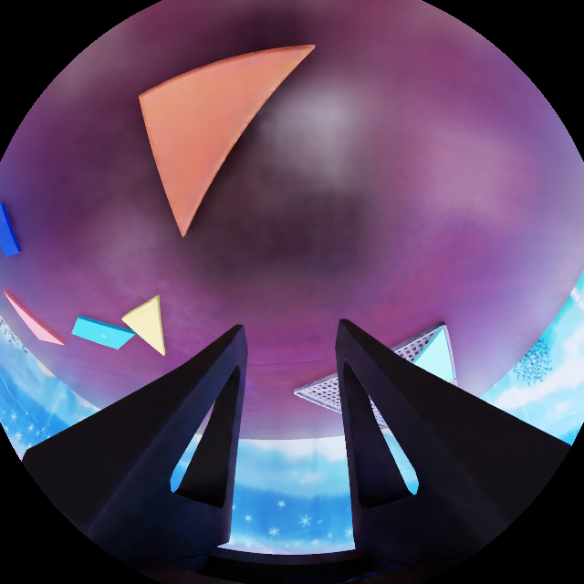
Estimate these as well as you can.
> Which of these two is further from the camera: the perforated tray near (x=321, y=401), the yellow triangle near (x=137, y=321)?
the perforated tray
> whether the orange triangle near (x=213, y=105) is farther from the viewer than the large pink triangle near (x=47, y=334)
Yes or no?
no
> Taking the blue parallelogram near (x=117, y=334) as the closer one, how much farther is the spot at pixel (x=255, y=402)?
0.083 m
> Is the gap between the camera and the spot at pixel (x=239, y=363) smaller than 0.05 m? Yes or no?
no
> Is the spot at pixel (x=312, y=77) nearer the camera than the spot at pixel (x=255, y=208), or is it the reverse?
the spot at pixel (x=312, y=77)
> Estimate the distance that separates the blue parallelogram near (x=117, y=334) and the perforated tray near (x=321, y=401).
0.209 m
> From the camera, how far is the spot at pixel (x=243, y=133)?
0.066 m
